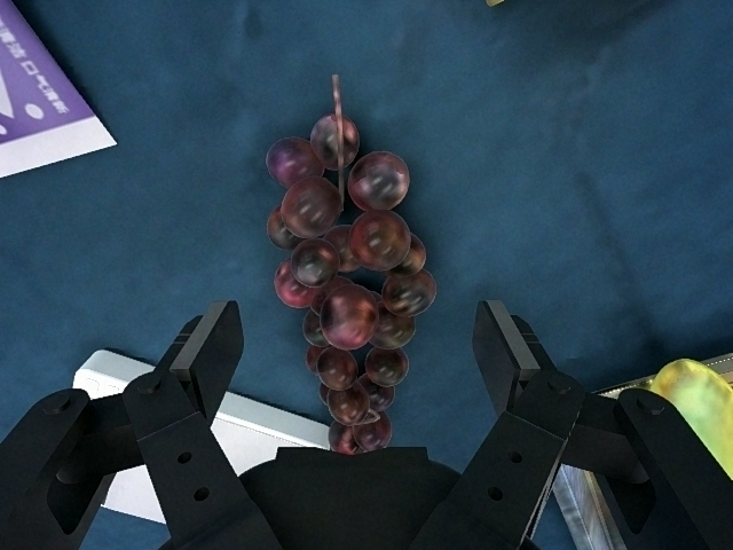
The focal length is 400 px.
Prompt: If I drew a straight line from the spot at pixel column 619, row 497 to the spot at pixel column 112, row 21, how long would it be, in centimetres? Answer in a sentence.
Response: The estimated distance from the spot at pixel column 112, row 21 to the spot at pixel column 619, row 497 is 19.7 cm.

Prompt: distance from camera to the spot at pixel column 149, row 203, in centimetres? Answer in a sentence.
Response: The spot at pixel column 149, row 203 has a depth from the camera of 15.8 cm.

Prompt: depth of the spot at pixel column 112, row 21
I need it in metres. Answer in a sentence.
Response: From where the picture was taken, the spot at pixel column 112, row 21 is about 0.129 m away.

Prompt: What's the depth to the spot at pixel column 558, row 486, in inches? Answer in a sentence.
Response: The distance between the lens and the spot at pixel column 558, row 486 is 8.4 in.

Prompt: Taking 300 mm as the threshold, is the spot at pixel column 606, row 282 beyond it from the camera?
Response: no

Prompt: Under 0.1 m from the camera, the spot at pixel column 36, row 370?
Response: no

